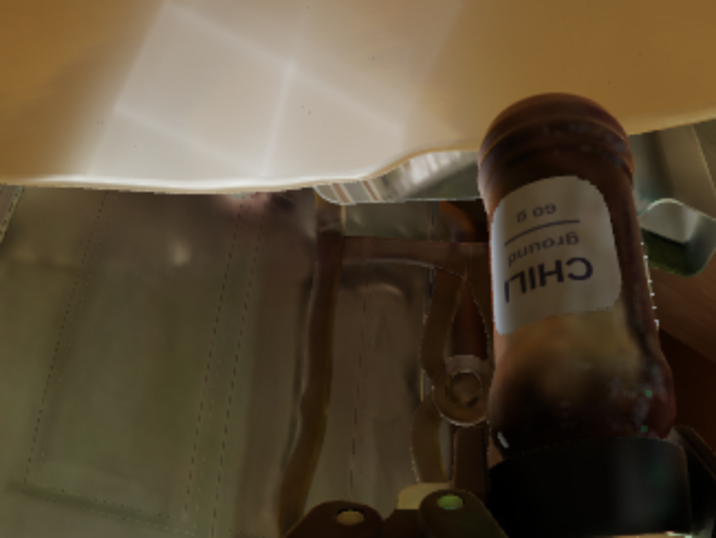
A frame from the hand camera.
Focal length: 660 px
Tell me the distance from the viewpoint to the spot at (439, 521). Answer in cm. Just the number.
10.7
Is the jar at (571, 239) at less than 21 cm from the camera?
Yes.
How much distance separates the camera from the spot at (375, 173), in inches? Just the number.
13.1
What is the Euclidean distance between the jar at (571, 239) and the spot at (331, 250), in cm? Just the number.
74.2
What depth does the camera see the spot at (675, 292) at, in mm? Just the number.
1769
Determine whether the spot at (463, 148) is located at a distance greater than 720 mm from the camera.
No.
